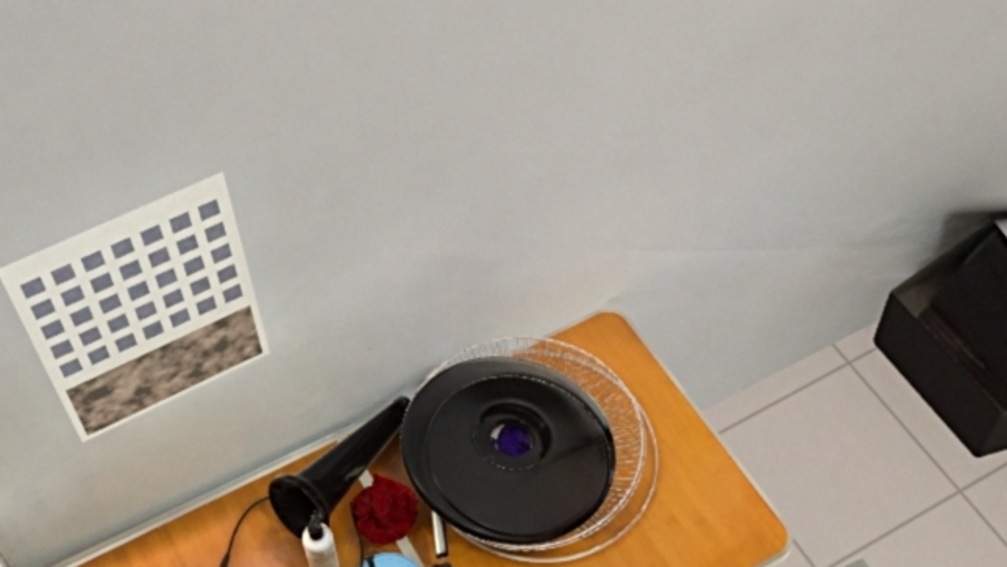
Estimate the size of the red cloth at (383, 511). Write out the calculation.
Actual size ≈ 11.8 cm
Opposite edges: (363, 537), (405, 485)
Size in the image = √((405 − 363)² + (537 − 485)²) = 67 px
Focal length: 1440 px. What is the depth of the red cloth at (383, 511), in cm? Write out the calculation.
Depth = focal length × actual size ÷ size in the image = 1440 × 11.8 ÷ 67 = 253.6 cm
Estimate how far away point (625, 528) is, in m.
2.51
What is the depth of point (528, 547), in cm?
243.3
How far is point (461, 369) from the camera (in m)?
2.65
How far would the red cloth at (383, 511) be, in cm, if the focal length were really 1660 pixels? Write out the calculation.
Depth = focal length × actual size ÷ size in the image = 1660 × 11.8 ÷ 67 = 292.4 cm
